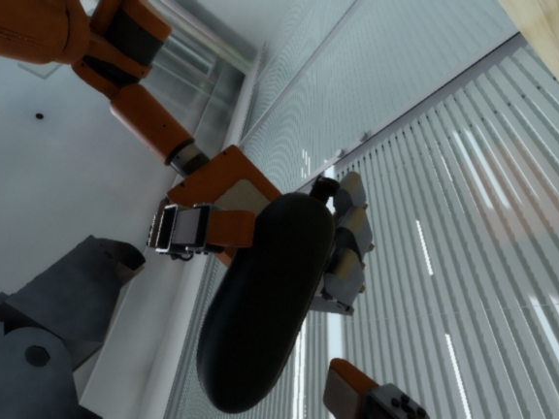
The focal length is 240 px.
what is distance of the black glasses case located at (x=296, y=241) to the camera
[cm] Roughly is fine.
17
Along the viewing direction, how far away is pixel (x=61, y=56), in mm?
199
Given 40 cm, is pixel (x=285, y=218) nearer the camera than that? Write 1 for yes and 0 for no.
1
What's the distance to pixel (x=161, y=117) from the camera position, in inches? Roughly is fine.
11
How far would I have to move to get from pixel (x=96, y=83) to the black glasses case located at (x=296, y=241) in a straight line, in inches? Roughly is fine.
11
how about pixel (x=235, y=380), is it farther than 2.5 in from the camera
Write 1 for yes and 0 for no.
1
